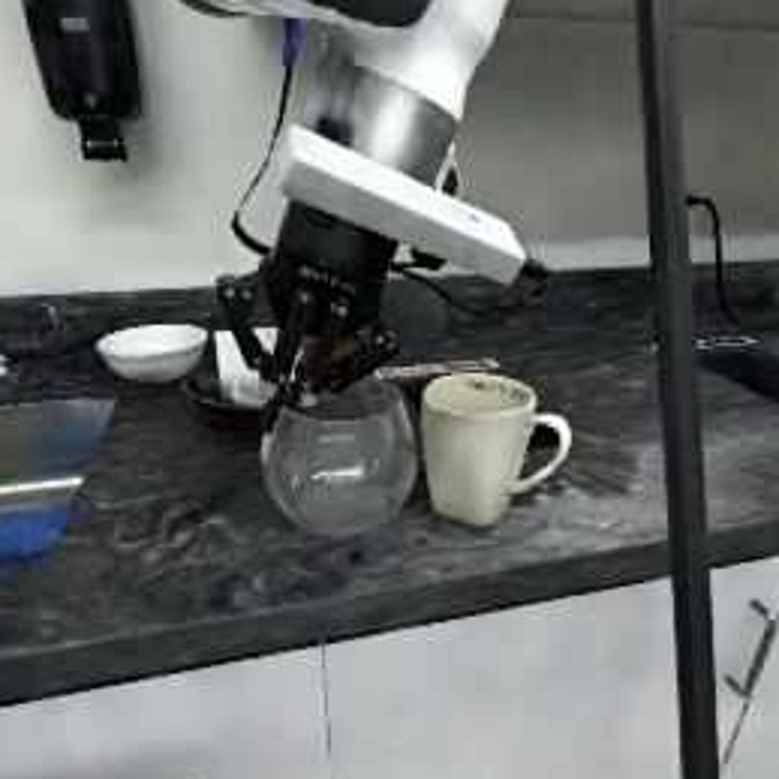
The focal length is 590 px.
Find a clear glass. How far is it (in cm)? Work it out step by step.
Location: (359, 428)
Opposite edges: (266, 487), (414, 437)
Size in pixels = √((414 - 266)² + (487 - 437)²) = 156 px
Actual size ≈ 11.2 cm
Distance = focal length · actual size / size in pixels = 590 · 11.2 / 156 = 42.4 cm
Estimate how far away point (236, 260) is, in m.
0.888
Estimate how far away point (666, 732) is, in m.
0.632
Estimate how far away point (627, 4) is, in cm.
76.6
